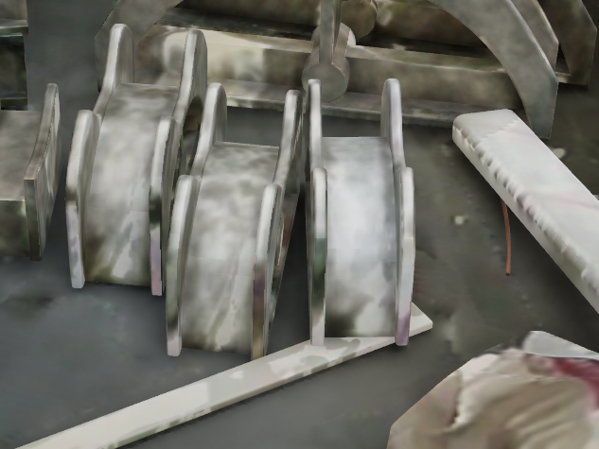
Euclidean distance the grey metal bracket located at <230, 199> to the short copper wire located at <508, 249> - 10.0 cm
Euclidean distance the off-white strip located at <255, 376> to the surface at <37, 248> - 9.1 cm
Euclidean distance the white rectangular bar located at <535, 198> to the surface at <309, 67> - 11.3 cm
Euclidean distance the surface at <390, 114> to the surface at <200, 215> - 7.2 cm
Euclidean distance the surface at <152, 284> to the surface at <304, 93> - 12.4 cm
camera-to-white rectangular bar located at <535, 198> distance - 50.7 cm
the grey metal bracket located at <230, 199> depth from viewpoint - 48.4 cm
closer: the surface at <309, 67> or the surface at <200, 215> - The surface at <200, 215>
